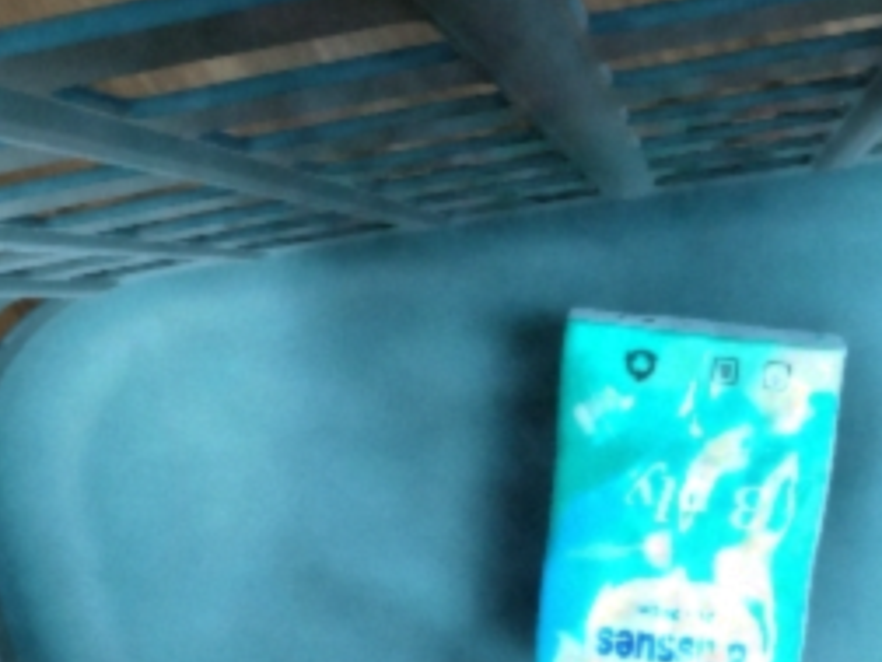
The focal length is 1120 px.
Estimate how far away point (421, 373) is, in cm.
23.1
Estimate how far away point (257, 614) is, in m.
0.249
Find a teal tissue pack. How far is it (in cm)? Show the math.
Position in the image: (687, 572)
Edge pixels: (553, 495), (822, 524)
Size in the image = sqrt((822 - 553)^2 + (524 - 495)^2) = 271 px
Physical size ≈ 5.0 cm
Depth = focal length * physical size / size in the image = 1120 * 5.0 / 271 = 20.7 cm
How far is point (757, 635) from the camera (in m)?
0.211
